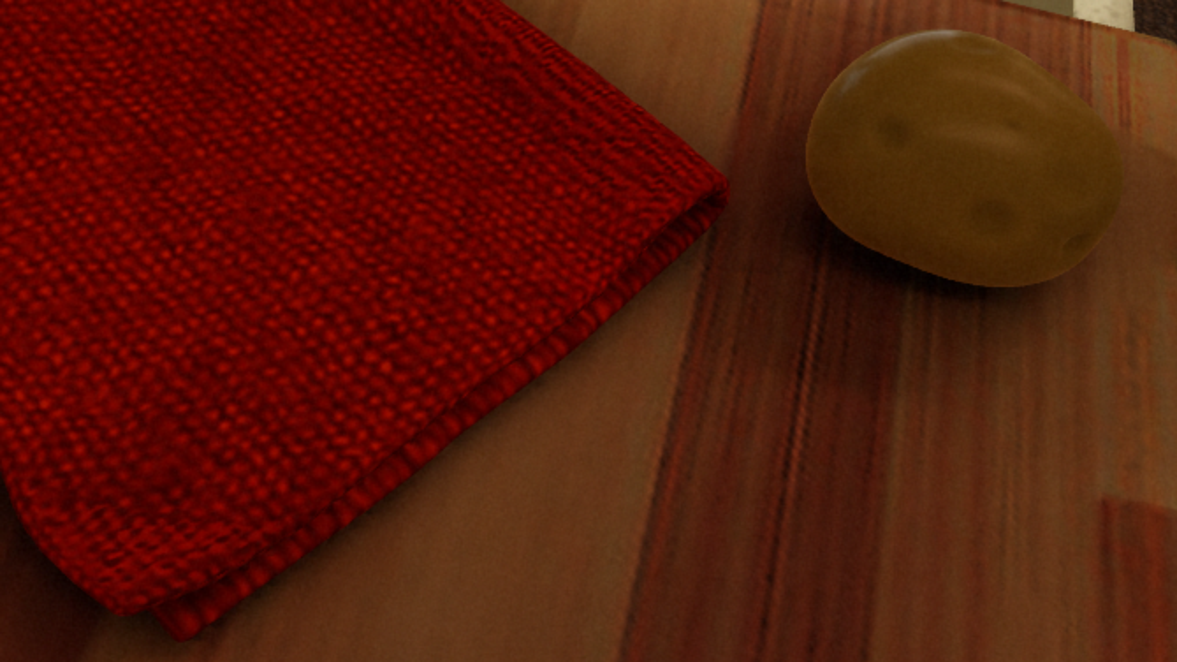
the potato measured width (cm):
4.4
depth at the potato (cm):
16.9
